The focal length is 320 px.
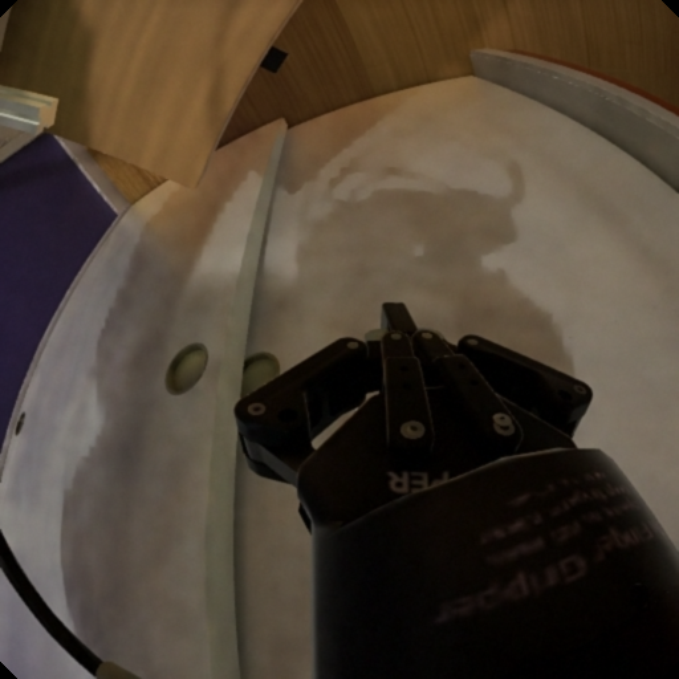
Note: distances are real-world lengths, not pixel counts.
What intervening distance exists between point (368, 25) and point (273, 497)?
3.683ft

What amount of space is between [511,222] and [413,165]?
0.221 m

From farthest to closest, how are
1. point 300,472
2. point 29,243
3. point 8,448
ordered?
point 29,243 > point 8,448 > point 300,472

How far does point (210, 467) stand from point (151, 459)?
78 millimetres

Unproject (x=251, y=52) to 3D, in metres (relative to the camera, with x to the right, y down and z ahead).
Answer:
(-0.061, -0.197, 0.153)

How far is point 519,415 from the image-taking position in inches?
3.40

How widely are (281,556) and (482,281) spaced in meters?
0.303

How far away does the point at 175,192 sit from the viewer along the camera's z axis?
0.763 m

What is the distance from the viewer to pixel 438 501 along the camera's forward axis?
0.040m

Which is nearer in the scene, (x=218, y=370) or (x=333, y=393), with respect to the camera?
(x=333, y=393)

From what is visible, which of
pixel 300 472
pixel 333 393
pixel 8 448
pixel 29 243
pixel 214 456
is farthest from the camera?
pixel 29 243

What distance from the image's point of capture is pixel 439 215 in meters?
0.368

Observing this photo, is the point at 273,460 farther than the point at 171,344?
No

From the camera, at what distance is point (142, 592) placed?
17.6cm

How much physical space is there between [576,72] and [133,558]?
1.018 m

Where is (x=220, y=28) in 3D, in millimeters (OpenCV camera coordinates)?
(-80, -210, 134)

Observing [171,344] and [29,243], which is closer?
[171,344]

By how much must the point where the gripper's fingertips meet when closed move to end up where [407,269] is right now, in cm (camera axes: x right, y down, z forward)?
(4.5, -6.4, 16.0)

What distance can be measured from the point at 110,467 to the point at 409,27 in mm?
1211

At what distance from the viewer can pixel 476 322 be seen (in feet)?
0.880

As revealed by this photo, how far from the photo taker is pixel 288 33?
628 millimetres

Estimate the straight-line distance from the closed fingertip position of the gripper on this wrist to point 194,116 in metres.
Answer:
0.210

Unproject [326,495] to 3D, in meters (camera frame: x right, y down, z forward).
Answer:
(-0.003, 0.035, 0.066)

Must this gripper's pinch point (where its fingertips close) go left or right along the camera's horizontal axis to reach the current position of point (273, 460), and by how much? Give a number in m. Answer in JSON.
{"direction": "left", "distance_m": 0.047}

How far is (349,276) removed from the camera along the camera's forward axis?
1.181 feet

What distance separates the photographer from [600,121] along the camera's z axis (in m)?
0.352

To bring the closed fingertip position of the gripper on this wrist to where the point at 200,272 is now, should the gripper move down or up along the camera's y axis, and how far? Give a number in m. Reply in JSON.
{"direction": "up", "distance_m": 0.081}
